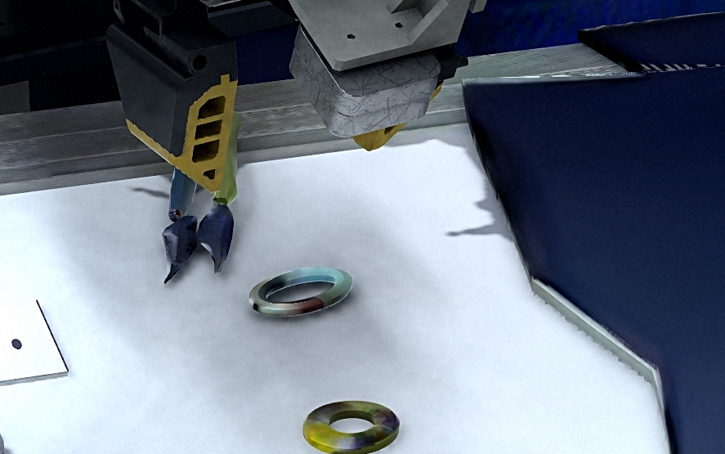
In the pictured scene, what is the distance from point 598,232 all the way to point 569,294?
56 millimetres

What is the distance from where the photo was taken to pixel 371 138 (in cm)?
131.9

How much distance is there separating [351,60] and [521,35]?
0.947 metres

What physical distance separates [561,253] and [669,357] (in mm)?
95

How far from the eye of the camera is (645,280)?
1337 mm

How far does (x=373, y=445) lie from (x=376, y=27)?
0.153 metres

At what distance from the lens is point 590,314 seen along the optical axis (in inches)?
51.68

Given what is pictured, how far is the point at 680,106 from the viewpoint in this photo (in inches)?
58.49

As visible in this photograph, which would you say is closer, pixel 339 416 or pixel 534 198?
pixel 339 416

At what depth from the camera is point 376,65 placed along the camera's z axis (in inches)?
47.38

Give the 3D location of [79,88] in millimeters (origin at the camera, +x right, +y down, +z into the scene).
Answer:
(-134, -65, 1594)

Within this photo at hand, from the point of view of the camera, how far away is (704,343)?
1.291m

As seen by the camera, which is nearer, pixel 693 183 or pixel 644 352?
pixel 644 352

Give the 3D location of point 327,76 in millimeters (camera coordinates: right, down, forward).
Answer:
(-13, -54, 1198)

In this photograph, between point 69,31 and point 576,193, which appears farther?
point 69,31

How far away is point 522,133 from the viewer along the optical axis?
146.1 centimetres

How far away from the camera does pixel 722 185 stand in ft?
4.641
